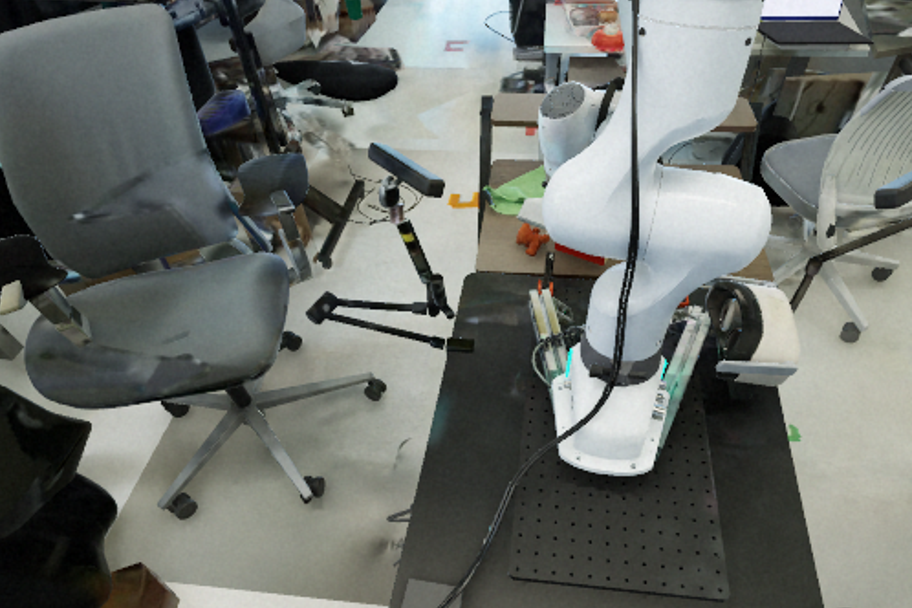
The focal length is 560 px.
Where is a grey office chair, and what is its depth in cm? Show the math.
Position in the image: (151, 187)
Endpoints: (31, 384), (277, 153)
Apparent size = √((277 - 31)² + (384 - 153)²) = 337 px
Actual size ≈ 77.9 cm
Distance from the camera = focal length × actual size / apparent size = 560 × 77.9 / 337 = 129.4 cm
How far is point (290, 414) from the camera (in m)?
1.869
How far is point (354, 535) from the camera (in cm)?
160.8
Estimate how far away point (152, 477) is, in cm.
174.0
